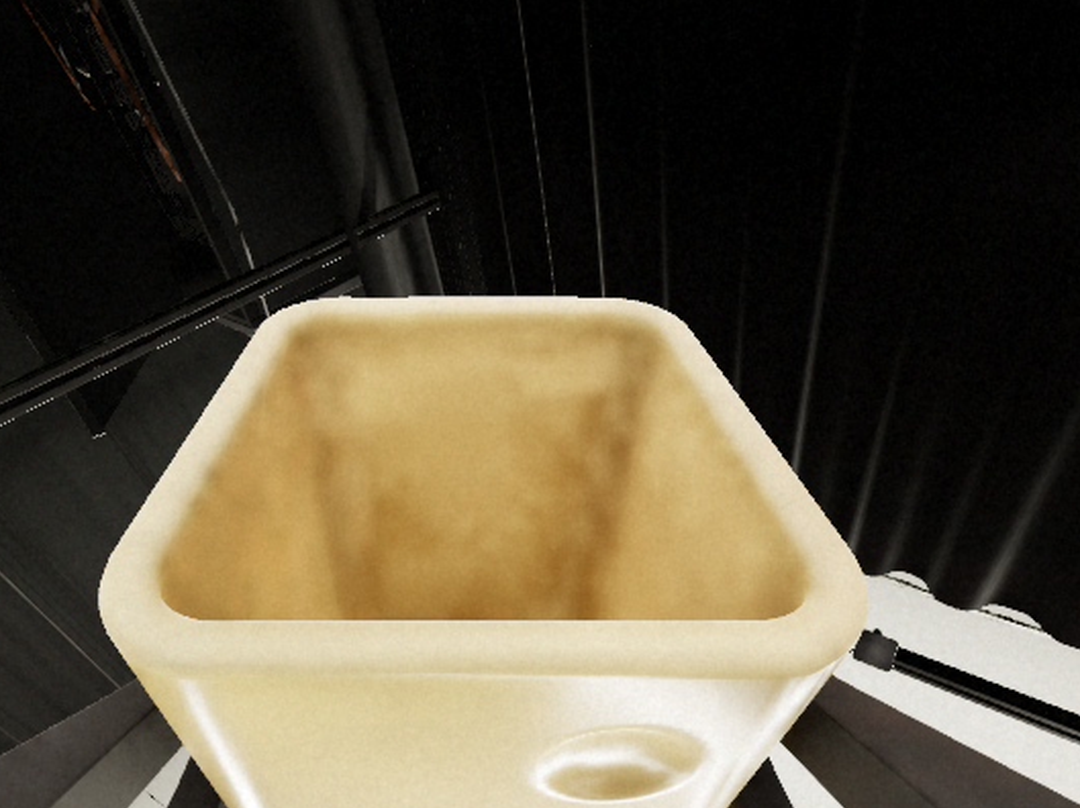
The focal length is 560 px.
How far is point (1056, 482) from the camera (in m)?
1.125
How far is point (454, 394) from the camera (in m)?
0.123
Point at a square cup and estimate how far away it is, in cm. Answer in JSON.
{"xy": [570, 674], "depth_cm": 5.0}
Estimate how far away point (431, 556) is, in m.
0.153
